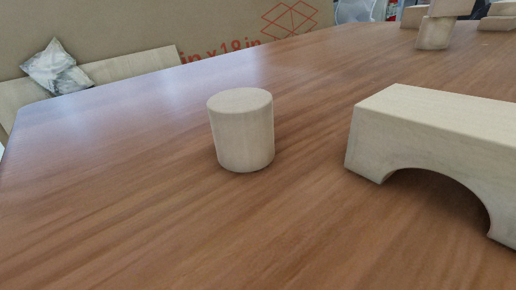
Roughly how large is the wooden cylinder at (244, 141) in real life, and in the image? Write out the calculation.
Real size ≈ 3.9 cm
Opposite edges: (237, 88), (249, 172)
Size in pixels = sqrt((249 - 237)^2 + (172 - 88)^2) = 85 px
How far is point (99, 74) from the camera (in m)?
0.284
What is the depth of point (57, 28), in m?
0.260
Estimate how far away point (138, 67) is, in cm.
30.7
